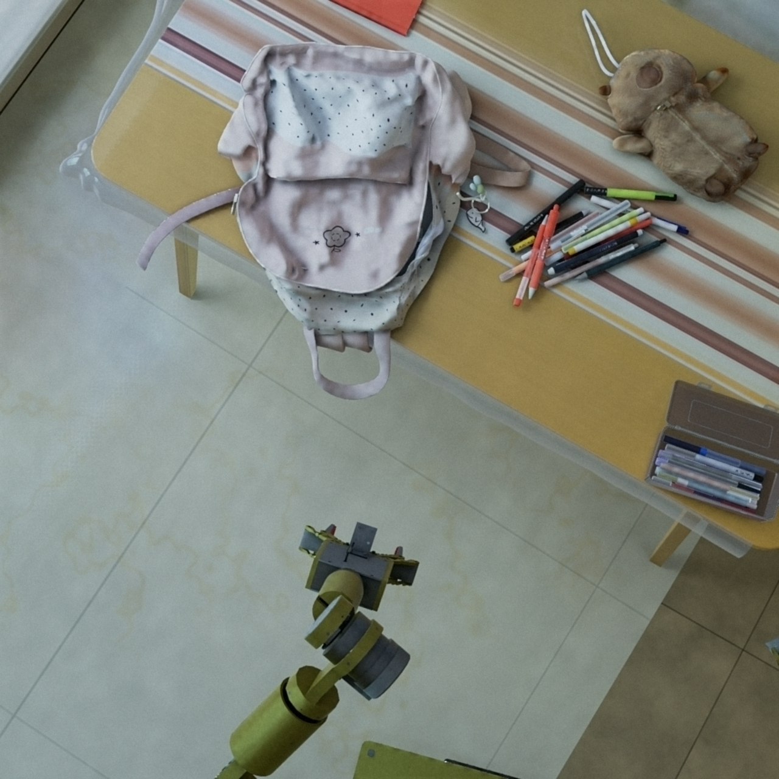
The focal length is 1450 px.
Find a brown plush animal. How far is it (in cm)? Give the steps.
Location: (672, 115)
Edges: (600, 67), (758, 160)
Size in the image = √((758 - 600)² + (160 - 67)²) = 183 px
True size ≈ 27.2 cm
Distance from the camera = focal length × true size / size in the image = 1450 × 27.2 / 183 = 215.5 cm
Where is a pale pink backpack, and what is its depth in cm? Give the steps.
Location: (338, 178)
Edges: (276, 292), (431, 59)
Size in the image = √((431 - 276)² + (292 - 59)²) = 280 px
True size ≈ 40.7 cm
Distance from the camera = focal length × true size / size in the image = 1450 × 40.7 / 280 = 210.8 cm
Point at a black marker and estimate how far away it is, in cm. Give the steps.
Location: (541, 214)
Edges: (506, 244), (584, 181)
Size in the image = √((584 - 506)² + (244 - 181)²) = 100 px
True size ≈ 15.1 cm
Distance from the camera = focal length × true size / size in the image = 1450 × 15.1 / 100 = 218.9 cm
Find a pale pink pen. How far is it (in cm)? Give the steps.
Location: (623, 251)
Edges: (544, 285), (638, 244)
Size in the image = √((638 - 544)² + (285 - 244)²) = 103 px
True size ≈ 15.3 cm
Distance from the camera = focal length × true size / size in the image = 1450 × 15.3 / 103 = 215.4 cm
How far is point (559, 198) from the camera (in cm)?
214.6
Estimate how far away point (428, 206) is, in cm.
215.2
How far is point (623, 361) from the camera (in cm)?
211.3
